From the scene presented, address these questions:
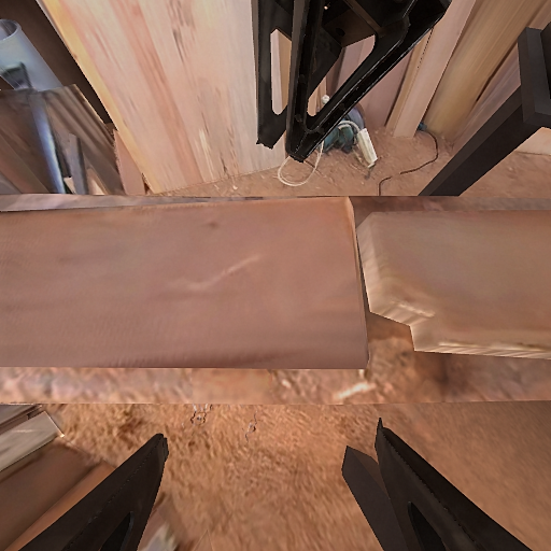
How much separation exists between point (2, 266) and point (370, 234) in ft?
0.958

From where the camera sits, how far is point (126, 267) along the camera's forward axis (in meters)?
0.151

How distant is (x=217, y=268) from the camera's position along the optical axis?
151 mm

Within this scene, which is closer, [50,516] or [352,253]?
[352,253]

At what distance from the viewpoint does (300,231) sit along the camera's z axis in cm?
16.3

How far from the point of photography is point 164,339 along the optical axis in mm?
133

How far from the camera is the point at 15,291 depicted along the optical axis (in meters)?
0.144

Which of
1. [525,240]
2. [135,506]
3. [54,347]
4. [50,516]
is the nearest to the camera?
[135,506]

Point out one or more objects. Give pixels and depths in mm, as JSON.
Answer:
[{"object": "short reddish-brown board", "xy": [253, 296], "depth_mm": 144}, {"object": "white power strip", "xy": [367, 157], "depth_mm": 947}]

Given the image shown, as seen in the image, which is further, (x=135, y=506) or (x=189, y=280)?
(x=189, y=280)

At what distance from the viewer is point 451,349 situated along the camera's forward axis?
0.469ft

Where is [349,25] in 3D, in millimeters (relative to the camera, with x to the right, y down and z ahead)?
(43, -148, 117)

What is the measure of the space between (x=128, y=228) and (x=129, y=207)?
2.2cm

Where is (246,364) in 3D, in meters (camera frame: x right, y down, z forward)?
(-0.018, 0.057, 0.128)

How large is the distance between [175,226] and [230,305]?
83mm

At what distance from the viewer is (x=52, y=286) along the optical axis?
0.145 metres

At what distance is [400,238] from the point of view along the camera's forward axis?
0.539 feet

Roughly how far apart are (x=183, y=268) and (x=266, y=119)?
4.96 inches
